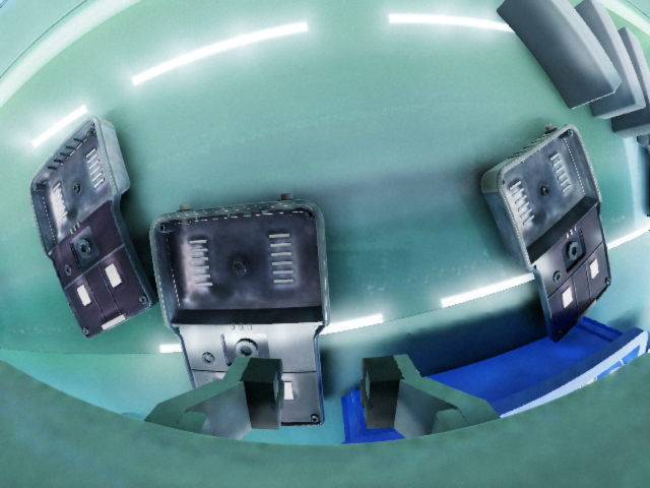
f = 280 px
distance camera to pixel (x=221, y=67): 15.4 cm
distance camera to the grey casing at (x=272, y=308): 16.0 cm
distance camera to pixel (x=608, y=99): 12.8 cm
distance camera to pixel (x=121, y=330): 17.1 cm
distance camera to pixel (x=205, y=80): 15.5 cm
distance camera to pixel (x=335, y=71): 15.5 cm
